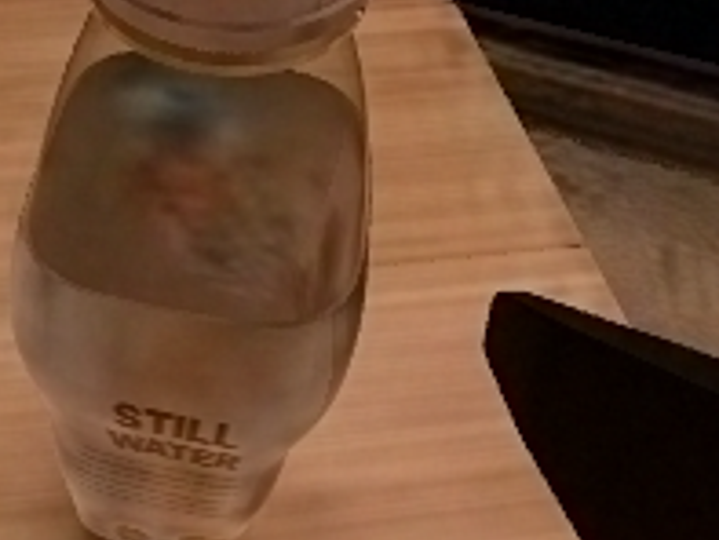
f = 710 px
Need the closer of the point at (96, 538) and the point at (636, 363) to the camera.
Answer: point at (636, 363)
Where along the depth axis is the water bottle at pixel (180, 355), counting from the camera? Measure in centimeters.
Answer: 9.6
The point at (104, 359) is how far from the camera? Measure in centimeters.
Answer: 9.8
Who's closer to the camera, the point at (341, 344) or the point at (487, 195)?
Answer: point at (341, 344)
